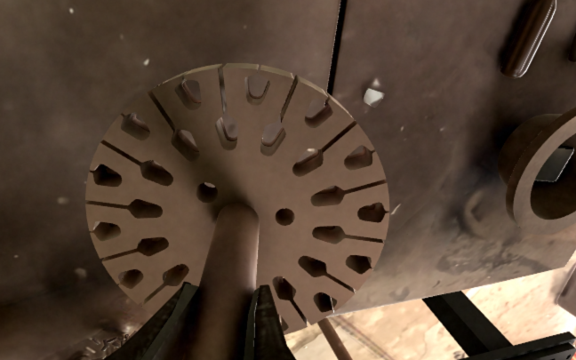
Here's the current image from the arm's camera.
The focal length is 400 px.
1. How far is the slotted disc @ [238, 231] from where the picture was taken in millimeters? Leave out the unit.
144
2. Along the viewing direction, how far away is the spot at [462, 294] in millimeters? Leave out the unit.
673
3. At what distance from the camera does the spot at [14, 290] appear in millimeters? Leave out the unit.
269
4. Find the distance between the slotted disc @ [238, 231] and the spot at [14, 290]. Report lengths in millimeters. Leave out the unit.
217
5. Which object has the greater depth, the spot at [271, 24] or the spot at [552, 103]?
spot at [552, 103]
